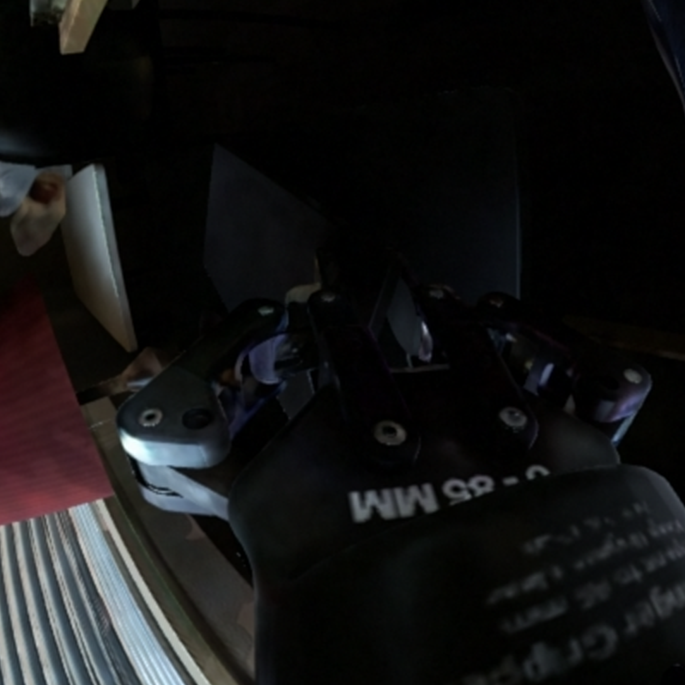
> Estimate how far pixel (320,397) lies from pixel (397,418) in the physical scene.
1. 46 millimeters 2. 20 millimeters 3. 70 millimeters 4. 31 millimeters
2.
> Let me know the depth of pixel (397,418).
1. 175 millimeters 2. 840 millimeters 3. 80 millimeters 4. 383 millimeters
3.
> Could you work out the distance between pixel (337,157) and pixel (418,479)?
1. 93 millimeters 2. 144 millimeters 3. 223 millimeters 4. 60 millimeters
3.
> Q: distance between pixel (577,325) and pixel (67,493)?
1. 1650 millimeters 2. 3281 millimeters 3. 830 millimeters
3.
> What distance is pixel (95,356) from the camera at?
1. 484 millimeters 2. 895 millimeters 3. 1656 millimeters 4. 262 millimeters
2.
